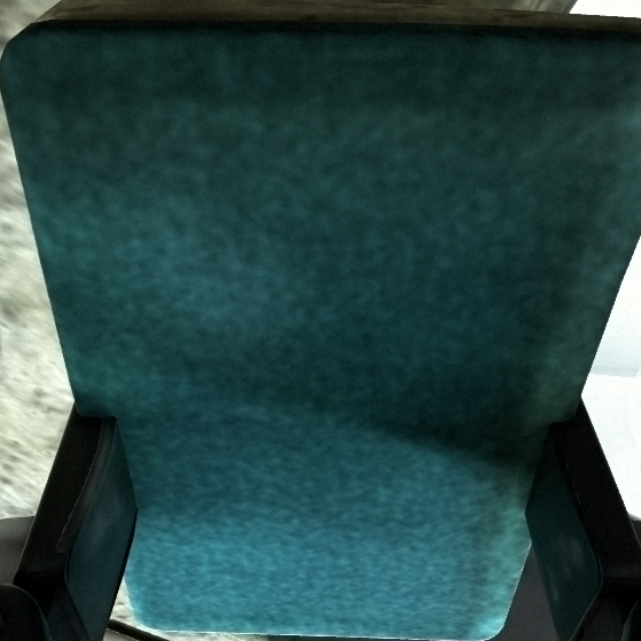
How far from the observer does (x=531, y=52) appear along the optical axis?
0.226 feet

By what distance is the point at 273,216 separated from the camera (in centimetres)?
8.0

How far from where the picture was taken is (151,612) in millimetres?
134

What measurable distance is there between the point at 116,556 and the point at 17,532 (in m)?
0.019

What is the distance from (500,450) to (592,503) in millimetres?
17

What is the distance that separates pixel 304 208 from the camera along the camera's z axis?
0.079 meters

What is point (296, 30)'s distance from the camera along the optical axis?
0.224 ft

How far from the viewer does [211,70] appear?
0.069 meters

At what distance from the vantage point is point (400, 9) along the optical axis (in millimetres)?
74

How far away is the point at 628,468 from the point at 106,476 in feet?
1.221

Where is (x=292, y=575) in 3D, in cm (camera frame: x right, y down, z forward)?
(-0.5, 4.7, 12.5)

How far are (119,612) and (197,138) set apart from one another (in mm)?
236

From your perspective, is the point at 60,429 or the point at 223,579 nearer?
the point at 223,579

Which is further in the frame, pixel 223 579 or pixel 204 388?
pixel 223 579

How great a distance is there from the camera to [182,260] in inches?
3.28

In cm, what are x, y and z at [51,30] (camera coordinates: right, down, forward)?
(-2.7, -3.0, 6.8)
